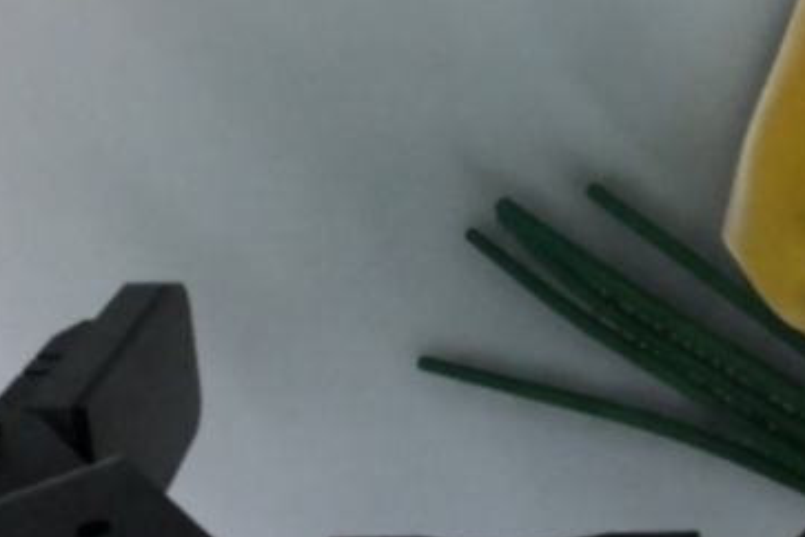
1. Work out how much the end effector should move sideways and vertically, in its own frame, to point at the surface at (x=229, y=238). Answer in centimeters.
Shift 7.3 cm left and 3.3 cm down.
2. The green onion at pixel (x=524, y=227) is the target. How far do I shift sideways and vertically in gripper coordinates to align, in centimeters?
It's 0.3 cm right and 2.7 cm down.
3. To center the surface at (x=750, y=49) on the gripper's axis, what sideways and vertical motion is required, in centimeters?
Shift 6.0 cm right and 1.4 cm up.
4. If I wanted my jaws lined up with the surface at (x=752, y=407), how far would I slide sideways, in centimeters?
About 6.5 cm right.
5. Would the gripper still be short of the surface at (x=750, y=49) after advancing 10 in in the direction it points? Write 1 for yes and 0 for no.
0
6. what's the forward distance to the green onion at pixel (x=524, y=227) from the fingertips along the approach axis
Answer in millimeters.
About 119 mm, forward only.
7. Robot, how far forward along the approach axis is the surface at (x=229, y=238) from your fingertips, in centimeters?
About 13.2 cm along the axis.
